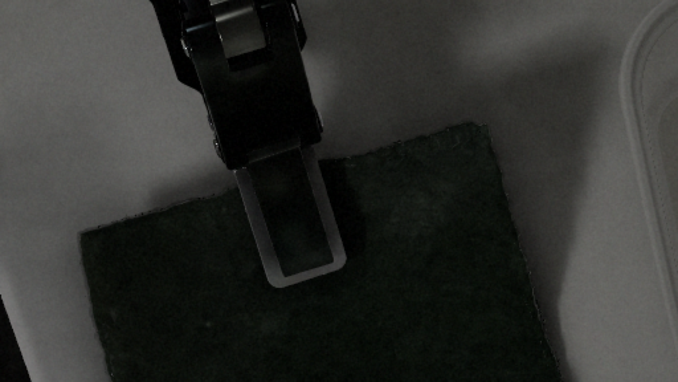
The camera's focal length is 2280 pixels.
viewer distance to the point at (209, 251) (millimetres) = 611
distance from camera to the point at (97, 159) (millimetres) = 650
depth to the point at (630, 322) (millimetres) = 640
